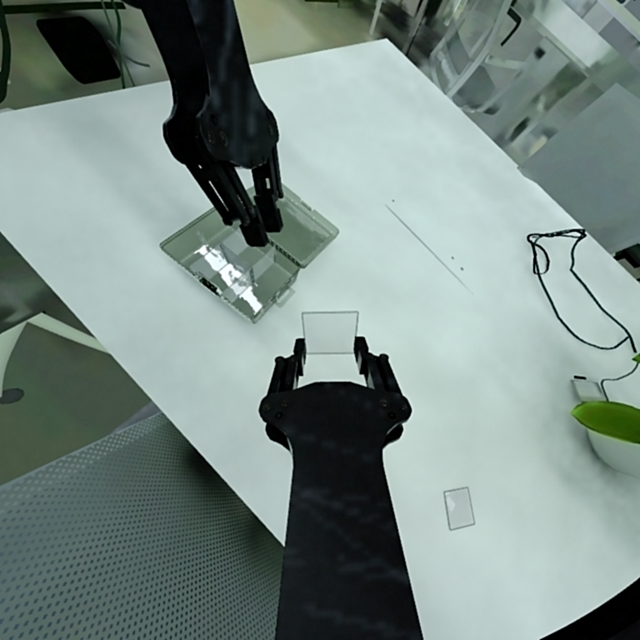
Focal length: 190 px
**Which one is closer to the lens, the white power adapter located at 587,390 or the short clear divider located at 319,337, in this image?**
The short clear divider.

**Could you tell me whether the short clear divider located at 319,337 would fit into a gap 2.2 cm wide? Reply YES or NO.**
NO.

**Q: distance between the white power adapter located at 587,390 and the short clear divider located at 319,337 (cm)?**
~65.8 cm.

